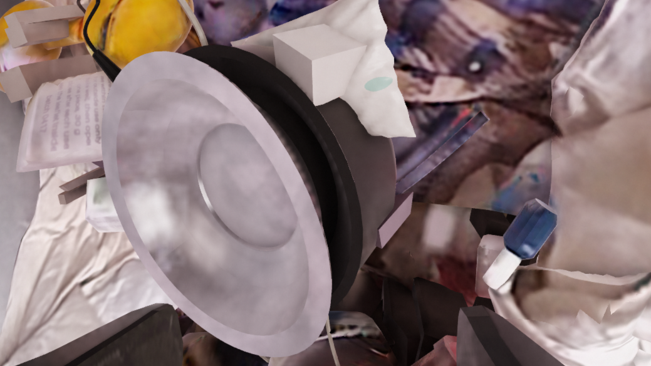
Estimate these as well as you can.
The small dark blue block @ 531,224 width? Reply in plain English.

It's about 1.7cm across.

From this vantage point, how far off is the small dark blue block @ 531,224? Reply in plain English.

Roughly 15.1cm from the viewpoint.

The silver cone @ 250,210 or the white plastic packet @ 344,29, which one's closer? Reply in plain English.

The white plastic packet, it seems.

